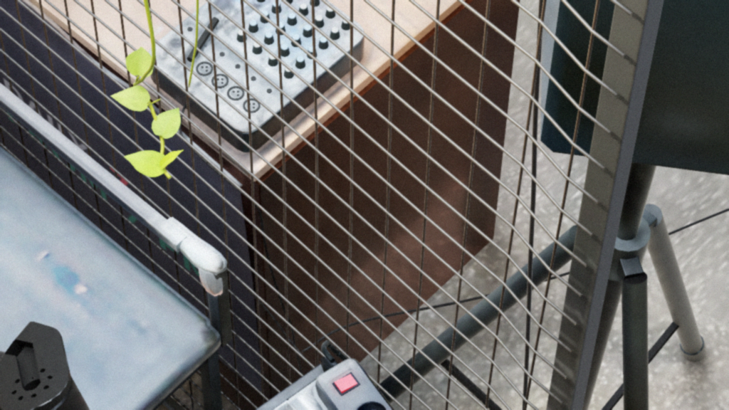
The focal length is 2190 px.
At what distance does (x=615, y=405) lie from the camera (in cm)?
345.5

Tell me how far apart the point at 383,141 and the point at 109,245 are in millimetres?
405

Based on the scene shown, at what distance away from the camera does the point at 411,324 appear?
138.75 inches

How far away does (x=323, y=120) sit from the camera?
9.327 feet

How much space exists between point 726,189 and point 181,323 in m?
1.145

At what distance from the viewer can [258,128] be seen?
2.519m

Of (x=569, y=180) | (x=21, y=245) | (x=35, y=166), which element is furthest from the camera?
(x=35, y=166)

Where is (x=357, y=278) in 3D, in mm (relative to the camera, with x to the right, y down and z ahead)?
(-10, 110, 3257)

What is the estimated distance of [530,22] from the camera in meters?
3.872

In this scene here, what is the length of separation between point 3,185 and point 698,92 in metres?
1.127

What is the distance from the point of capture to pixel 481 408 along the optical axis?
344.3cm

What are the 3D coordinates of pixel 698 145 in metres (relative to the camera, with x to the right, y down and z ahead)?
(0.372, -0.066, 2.436)

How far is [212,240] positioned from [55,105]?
1.054 ft

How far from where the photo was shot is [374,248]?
10.606ft

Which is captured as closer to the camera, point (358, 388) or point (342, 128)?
point (358, 388)

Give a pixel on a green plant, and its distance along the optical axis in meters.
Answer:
(146, 160), 2.121 meters

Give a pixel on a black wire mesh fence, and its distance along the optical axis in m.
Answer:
(565, 390), 2.325 m

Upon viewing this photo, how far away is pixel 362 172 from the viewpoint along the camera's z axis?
3.027 metres

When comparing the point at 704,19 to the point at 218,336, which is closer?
the point at 704,19
